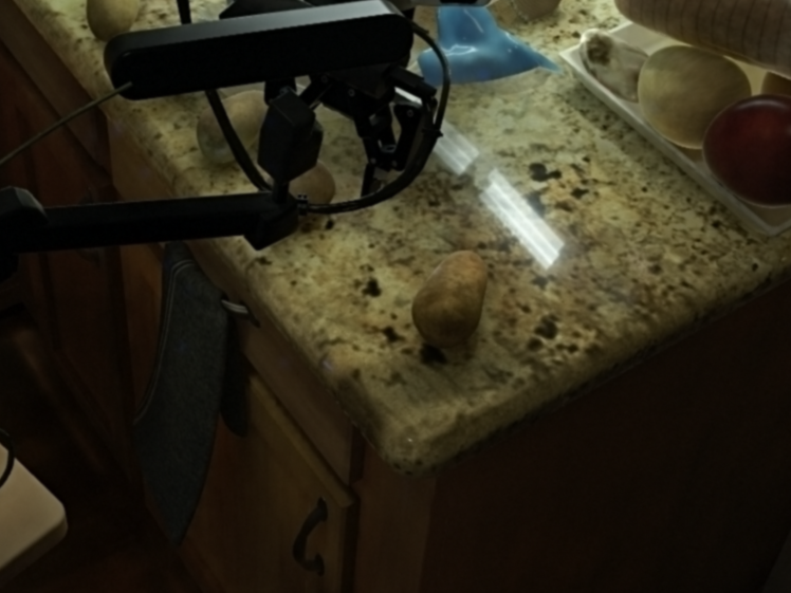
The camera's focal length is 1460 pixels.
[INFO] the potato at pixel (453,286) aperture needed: 0.052 m
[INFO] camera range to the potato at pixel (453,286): 1.113 m
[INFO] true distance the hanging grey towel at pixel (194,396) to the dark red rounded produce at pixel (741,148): 0.542 m
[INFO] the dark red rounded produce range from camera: 1.185 m
